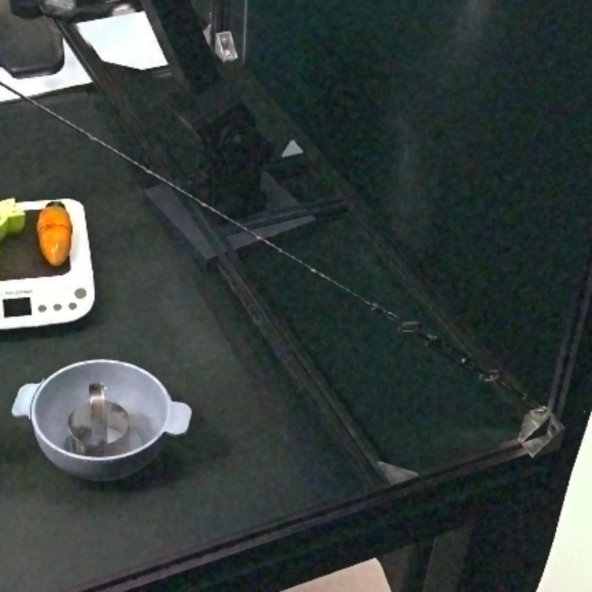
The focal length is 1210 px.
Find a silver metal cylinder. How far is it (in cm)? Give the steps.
Location: (81, 420)
Edges: (68, 420), (129, 420)
Span in pixels = 129 − 68 = 61 px
True span ≈ 5.4 cm
Distance = focal length × true span ÷ span in pixels = 1210 × 5.4 ÷ 61 = 107.1 cm
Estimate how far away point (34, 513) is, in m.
1.032
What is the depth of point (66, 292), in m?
1.200
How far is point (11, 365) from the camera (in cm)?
116.5
